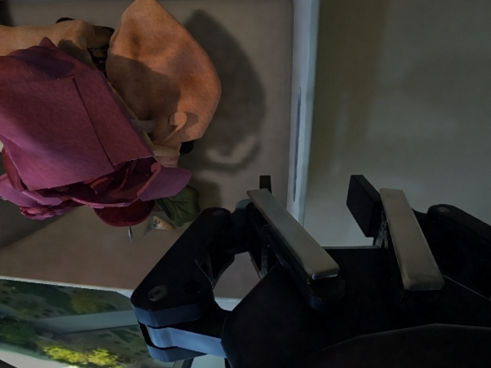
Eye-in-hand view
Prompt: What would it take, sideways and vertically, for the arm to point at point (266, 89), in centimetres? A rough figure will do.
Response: left 2; up 4

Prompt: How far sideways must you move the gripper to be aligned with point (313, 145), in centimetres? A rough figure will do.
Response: right 4

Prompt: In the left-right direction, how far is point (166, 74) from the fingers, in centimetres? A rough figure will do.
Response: left 11

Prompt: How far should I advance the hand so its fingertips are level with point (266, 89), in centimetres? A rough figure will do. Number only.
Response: 19

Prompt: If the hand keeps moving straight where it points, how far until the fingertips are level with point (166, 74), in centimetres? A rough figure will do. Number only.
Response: 9

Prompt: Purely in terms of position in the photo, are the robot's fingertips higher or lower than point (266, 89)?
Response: lower

